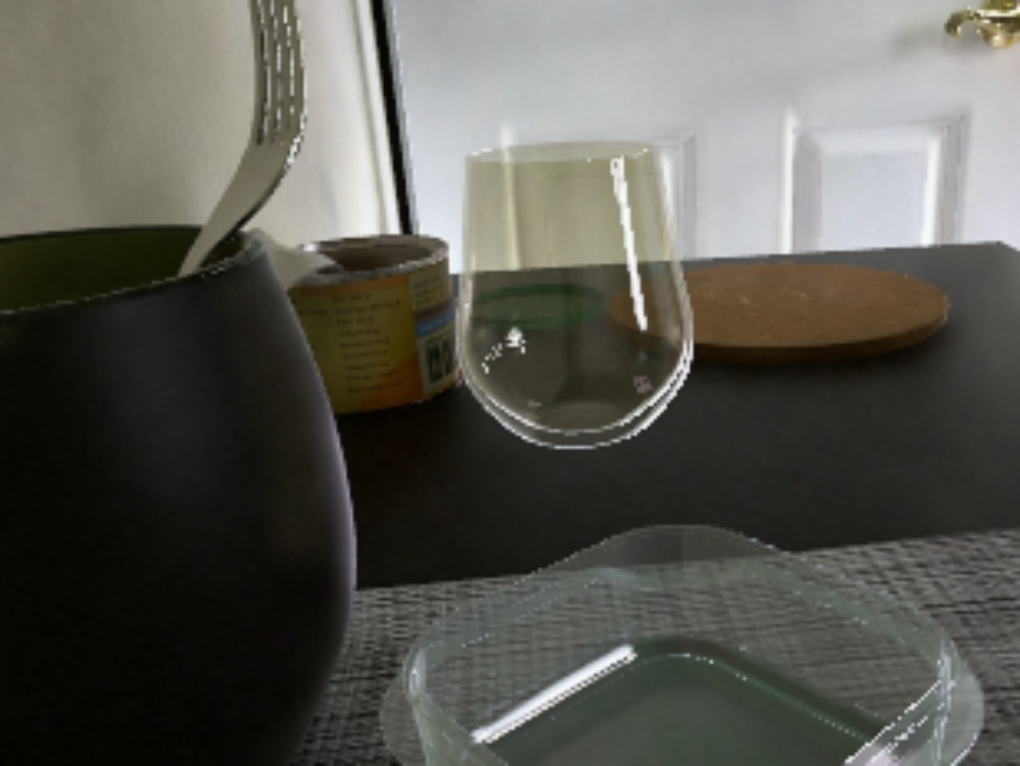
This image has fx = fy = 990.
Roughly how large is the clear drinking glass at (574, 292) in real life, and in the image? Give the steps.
Physical span ≈ 12.3 cm
Endpoints: (574, 142), (574, 448)
Apparent span = 448 - 142 = 306 px
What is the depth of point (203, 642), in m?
0.164
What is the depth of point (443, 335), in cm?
43.8
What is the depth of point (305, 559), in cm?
18.1
